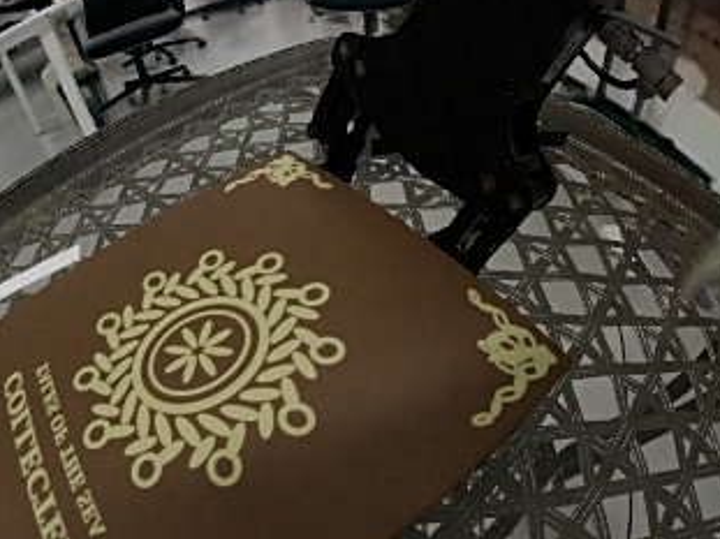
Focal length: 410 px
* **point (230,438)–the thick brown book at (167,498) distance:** 0.9 inches
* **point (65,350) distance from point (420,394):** 4.5 inches
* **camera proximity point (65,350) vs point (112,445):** point (112,445)
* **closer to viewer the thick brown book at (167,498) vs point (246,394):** the thick brown book at (167,498)
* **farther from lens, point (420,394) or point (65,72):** point (65,72)
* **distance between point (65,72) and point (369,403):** 62.3 inches
